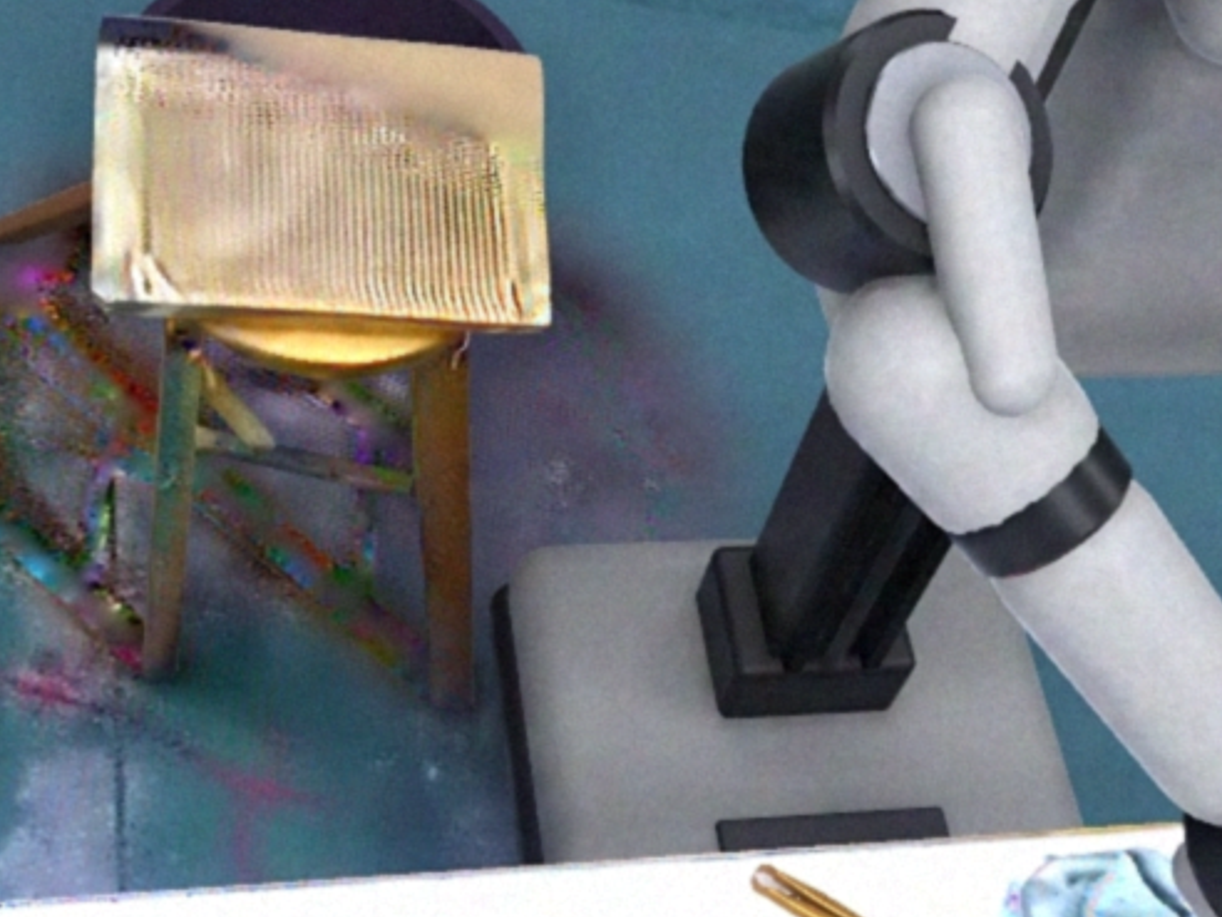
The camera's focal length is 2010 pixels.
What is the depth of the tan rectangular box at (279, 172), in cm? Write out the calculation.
Real size ~ 33.6 cm
Opposite edges: (94, 163), (543, 185)
Size in pixels = sqrt((543 - 94)**2 + (185 - 163)**2) = 450 px
Depth = focal length * real size / size in pixels = 2010 * 33.6 / 450 = 150.1 cm
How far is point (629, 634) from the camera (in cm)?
177.2
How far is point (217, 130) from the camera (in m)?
1.52
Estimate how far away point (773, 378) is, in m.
2.21
